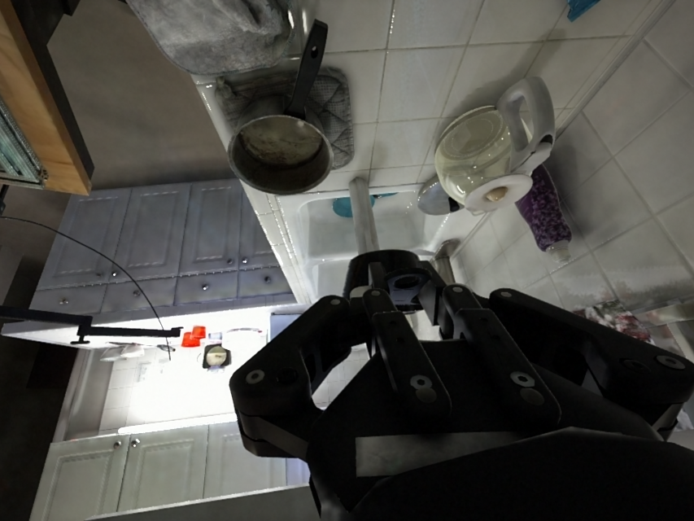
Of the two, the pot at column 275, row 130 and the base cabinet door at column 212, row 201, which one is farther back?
the base cabinet door
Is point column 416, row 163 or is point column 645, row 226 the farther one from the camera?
point column 416, row 163
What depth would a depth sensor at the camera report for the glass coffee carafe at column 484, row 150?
~42.8 centimetres
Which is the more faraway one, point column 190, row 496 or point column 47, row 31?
point column 190, row 496
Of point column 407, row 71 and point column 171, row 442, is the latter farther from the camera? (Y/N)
Y
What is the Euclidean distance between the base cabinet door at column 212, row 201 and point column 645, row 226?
~173.2 centimetres
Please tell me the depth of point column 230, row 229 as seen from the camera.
~153.2 centimetres
